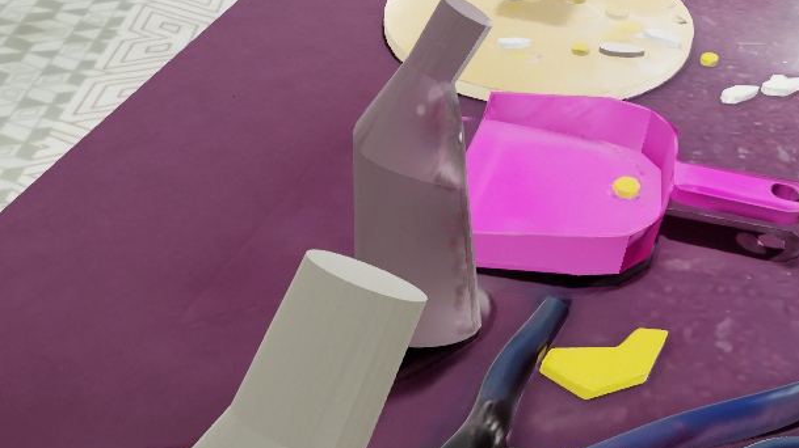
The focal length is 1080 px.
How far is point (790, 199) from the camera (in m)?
0.55
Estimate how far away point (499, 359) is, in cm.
46.3
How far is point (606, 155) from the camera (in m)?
0.61
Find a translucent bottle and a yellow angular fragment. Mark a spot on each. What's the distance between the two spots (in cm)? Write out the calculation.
Translucent bottle: pixel (424, 231), depth ≈ 43.7 cm
Yellow angular fragment: pixel (570, 364), depth ≈ 47.3 cm
Gap across the image ≈ 8.4 cm
Depth gap = 47.3 - 43.7 = 3.6 cm
Straight-line distance = sqrt(gap across the image^2 + depth gap^2) = sqrt(8.4^2 + 3.6^2) = 9.1 cm
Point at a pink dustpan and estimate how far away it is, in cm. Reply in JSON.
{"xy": [567, 143], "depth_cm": 61.3}
